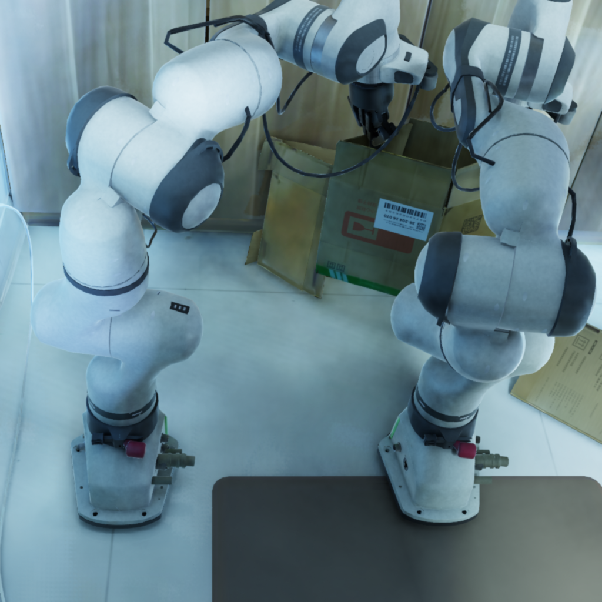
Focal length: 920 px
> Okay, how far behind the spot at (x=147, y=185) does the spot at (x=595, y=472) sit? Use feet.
2.1 ft more distance.
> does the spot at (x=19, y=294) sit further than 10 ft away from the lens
no
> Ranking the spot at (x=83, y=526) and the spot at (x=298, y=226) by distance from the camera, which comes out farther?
I think the spot at (x=298, y=226).
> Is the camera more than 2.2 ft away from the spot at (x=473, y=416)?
yes
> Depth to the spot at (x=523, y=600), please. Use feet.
Approximately 5.0 ft.
